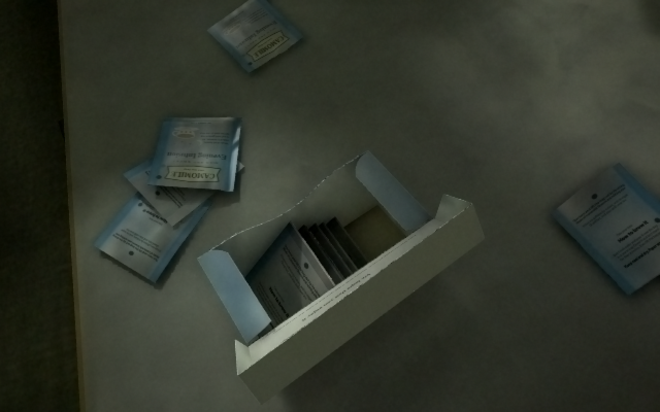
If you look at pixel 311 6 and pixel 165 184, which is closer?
pixel 165 184

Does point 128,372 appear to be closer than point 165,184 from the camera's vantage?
Yes

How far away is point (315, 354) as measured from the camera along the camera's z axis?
0.871 feet

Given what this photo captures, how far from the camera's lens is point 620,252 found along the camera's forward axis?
0.40 meters

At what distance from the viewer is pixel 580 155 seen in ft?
1.45

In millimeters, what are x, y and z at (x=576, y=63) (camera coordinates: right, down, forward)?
(203, -117, 480)

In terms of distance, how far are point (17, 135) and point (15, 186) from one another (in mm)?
120

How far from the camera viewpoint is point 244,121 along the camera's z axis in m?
0.50

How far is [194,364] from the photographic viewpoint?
1.355 feet

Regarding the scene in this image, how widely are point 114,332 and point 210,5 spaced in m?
0.32

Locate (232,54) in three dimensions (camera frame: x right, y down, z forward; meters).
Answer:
(-0.089, -0.139, 0.533)

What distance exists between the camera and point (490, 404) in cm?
37.4

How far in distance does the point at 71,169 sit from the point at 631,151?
1.492ft

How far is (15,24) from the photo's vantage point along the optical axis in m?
1.29

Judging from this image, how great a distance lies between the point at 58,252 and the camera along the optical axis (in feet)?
3.31

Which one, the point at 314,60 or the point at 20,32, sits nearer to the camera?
the point at 314,60

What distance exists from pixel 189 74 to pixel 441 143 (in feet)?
0.79
